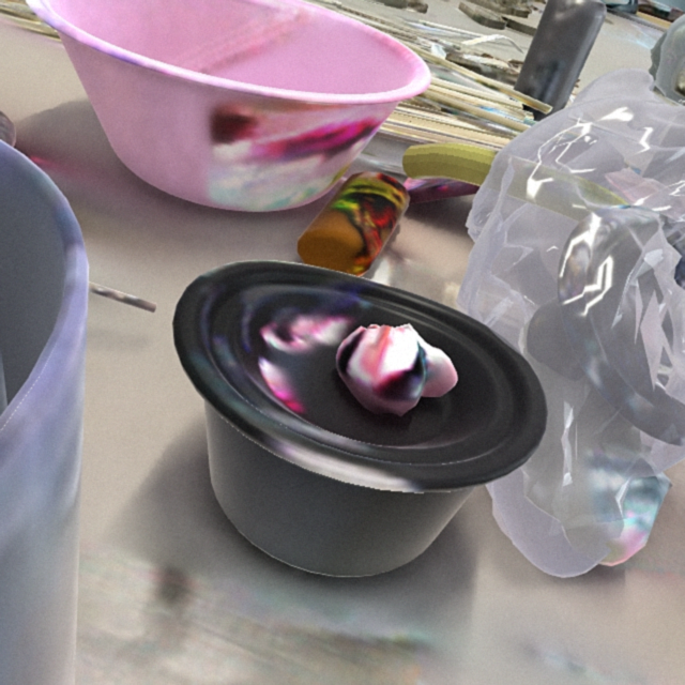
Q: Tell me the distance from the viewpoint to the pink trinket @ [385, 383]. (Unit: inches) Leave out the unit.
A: 7.1
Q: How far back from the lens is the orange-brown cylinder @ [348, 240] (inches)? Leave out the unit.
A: 12.8
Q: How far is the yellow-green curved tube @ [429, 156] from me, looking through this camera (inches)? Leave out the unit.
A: 13.1
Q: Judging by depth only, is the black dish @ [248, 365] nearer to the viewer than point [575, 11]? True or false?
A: True.
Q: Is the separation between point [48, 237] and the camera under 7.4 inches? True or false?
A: True.
